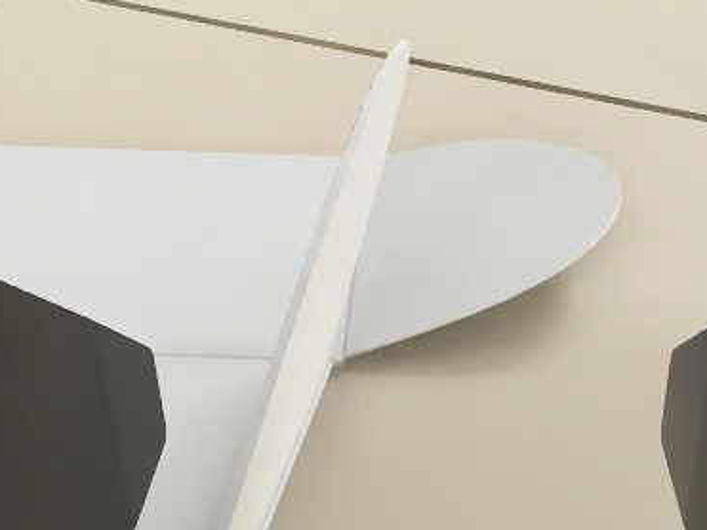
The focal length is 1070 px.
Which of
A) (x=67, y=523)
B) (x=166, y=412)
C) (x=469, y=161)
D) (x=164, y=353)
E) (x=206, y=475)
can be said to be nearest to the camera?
(x=67, y=523)

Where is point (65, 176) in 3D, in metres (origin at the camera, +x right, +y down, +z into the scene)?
(-0.076, -0.023, 0.293)

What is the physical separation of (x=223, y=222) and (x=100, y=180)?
39 mm

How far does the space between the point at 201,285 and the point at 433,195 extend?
0.062 metres

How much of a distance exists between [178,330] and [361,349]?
0.042 meters

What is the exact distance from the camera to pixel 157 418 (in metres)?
0.112

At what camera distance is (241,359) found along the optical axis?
237 millimetres

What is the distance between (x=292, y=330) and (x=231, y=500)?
17 millimetres

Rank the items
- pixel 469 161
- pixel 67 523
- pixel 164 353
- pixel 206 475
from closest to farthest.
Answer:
1. pixel 67 523
2. pixel 206 475
3. pixel 164 353
4. pixel 469 161

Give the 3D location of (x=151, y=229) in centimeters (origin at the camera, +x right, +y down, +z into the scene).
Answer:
(-5.0, -0.9, 27.4)

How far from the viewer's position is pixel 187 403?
0.205 meters

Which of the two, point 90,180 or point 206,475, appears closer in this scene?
point 206,475

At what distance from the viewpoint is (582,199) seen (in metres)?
0.248

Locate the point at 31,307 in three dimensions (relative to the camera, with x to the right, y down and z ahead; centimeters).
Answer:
(-2.4, 0.3, 8.1)

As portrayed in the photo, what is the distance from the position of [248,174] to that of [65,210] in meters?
0.048

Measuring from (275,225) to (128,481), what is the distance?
0.174 m

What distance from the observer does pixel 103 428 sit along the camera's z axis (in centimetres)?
9.6

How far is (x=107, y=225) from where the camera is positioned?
0.276 metres

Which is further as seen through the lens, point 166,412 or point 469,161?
point 469,161

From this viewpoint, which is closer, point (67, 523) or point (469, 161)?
point (67, 523)

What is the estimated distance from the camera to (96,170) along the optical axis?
294 millimetres

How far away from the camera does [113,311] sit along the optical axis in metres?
0.251

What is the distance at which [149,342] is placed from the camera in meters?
0.243
